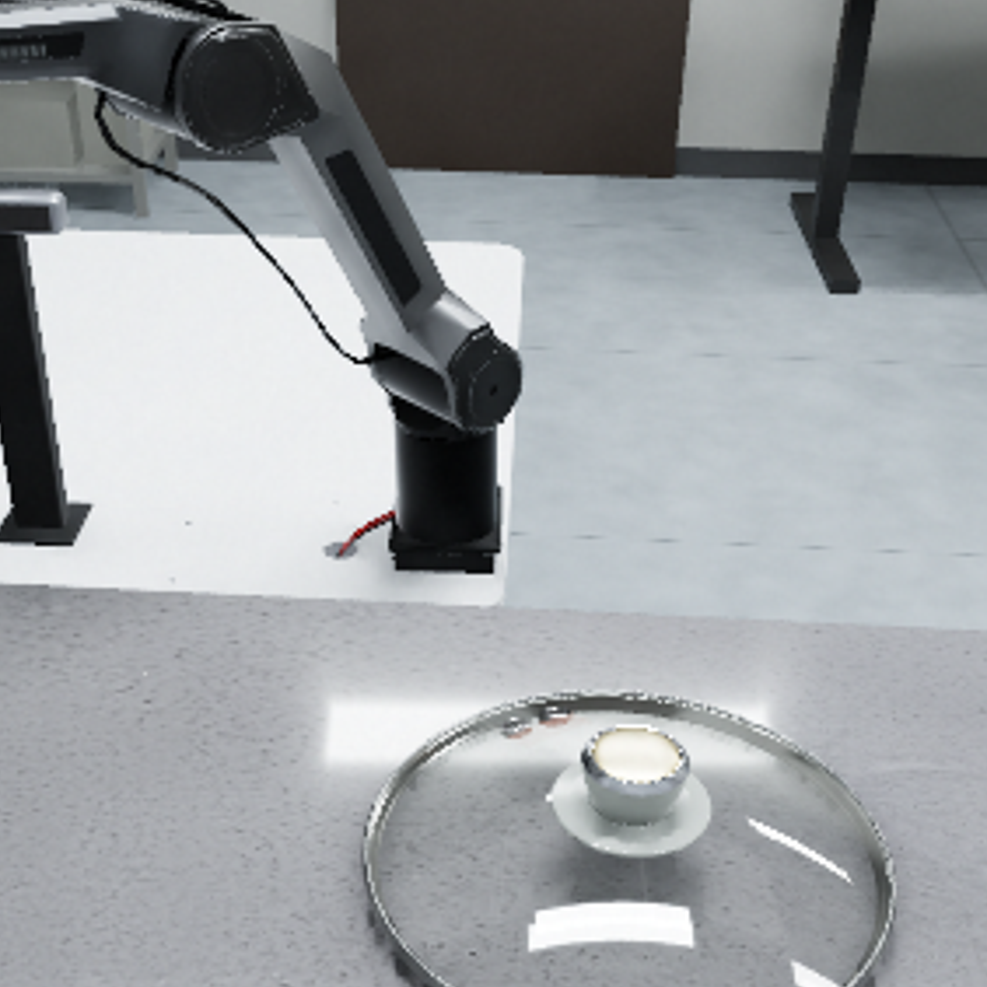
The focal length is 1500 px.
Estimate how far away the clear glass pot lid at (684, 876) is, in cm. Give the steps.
Actual size ≈ 23.0 cm
Opposite edges: (364, 876), (896, 876)
Size in pixels = 896 − 364 = 532 px
Distance = focal length × actual size ÷ size in pixels = 1500 × 23.0 ÷ 532 = 64.8 cm
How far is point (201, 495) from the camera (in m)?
1.145
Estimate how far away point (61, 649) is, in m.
0.803
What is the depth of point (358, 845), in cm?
67.9
